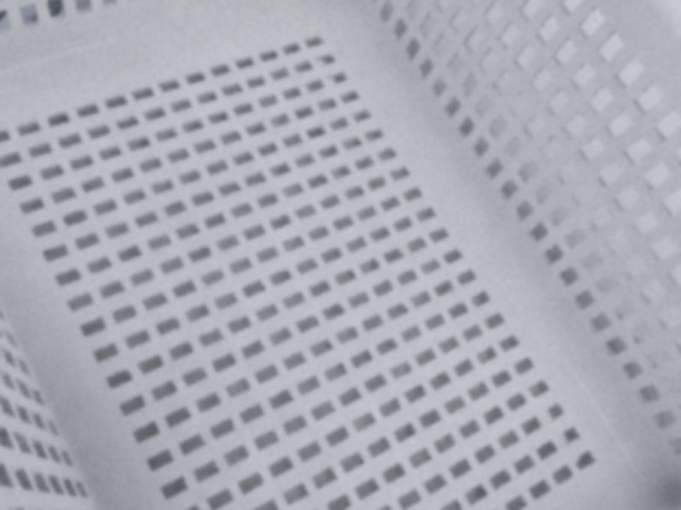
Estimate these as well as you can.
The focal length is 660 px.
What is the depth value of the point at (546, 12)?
I'd say 26.4 cm.
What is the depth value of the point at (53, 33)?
I'd say 28.3 cm.
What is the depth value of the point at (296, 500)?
I'd say 23.3 cm.
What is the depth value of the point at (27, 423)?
I'd say 17.4 cm.
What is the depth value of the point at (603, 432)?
I'd say 27.5 cm.
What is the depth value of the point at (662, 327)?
I'd say 25.6 cm.
